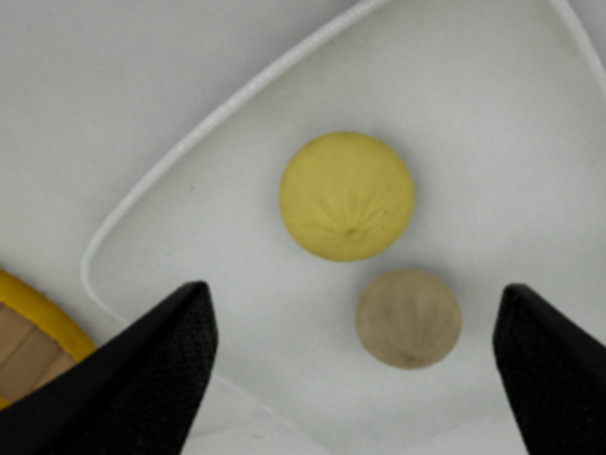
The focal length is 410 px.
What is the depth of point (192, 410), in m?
0.094
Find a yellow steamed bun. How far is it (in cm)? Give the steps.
Location: (352, 203)
Edge pixels: (277, 196), (414, 196)
Size in pixels = 414 − 277 = 137 px
Real size ≈ 5.1 cm
Distance = focal length × real size / size in pixels = 410 × 5.1 / 137 = 15.3 cm
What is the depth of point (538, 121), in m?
0.161
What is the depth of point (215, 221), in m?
0.187
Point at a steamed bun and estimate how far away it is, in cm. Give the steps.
Location: (406, 340)
Edge pixels: (355, 319), (461, 319)
Size in pixels = 461 − 355 = 106 px
Real size ≈ 4.9 cm
Distance = focal length × real size / size in pixels = 410 × 4.9 / 106 = 19.0 cm
